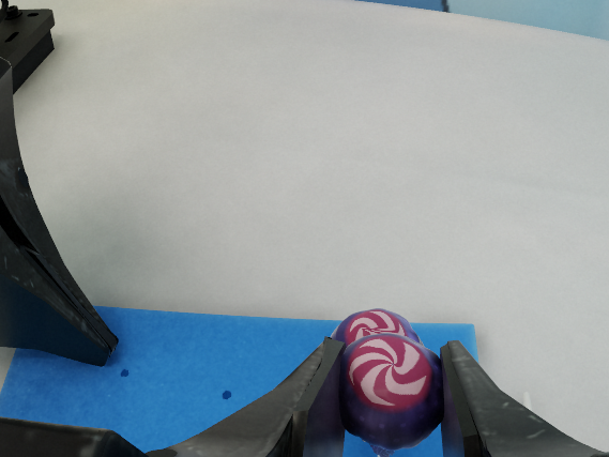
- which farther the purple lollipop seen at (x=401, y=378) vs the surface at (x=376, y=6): The surface at (x=376, y=6).
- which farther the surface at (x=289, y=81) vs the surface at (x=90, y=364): The surface at (x=289, y=81).
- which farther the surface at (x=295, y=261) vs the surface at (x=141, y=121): The surface at (x=141, y=121).
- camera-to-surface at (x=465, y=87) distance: 400 millimeters.
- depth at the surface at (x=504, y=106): 384 millimeters.
